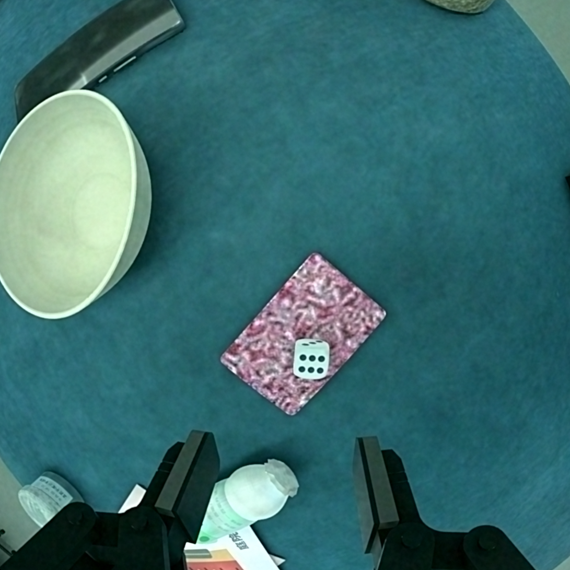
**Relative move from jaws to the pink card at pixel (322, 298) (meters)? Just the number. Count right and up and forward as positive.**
0.015, 0.030, 0.086

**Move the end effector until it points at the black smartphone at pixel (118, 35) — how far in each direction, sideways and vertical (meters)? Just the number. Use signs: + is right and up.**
-0.132, 0.212

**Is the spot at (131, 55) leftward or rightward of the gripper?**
left

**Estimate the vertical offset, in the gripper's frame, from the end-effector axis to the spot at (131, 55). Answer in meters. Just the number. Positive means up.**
0.190

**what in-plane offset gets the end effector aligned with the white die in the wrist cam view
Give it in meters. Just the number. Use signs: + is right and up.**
0.008, 0.005

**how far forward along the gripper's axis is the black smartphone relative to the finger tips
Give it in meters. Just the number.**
0.110

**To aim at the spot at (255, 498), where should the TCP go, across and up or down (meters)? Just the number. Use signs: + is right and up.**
-0.022, -0.075

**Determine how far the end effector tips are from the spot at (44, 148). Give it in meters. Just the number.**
0.209

